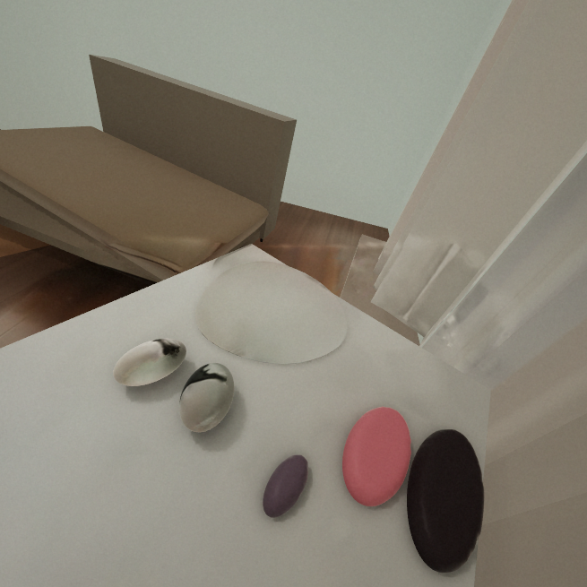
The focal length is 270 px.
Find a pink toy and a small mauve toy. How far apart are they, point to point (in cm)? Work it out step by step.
Pink toy: pixel (379, 441), depth ≈ 27.9 cm
Small mauve toy: pixel (296, 468), depth ≈ 24.3 cm
Offset across the image ≈ 8.8 cm
Depth offset = 27.9 - 24.3 = 3.6 cm
Total distance = √(offset across the image² + depth offset²) = √(8.8² + 3.6²) = 9.5 cm
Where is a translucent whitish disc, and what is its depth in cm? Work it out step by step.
Location: (280, 322)
Edge pixels: (204, 291), (344, 338)
Apparent size = √((344 - 204)² + (338 - 291)²) = 148 px
True size ≈ 22.8 cm
Depth = focal length · true size / apparent size = 270 · 22.8 / 148 = 41.6 cm
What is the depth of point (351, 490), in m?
0.250
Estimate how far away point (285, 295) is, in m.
0.453
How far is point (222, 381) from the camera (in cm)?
26.4
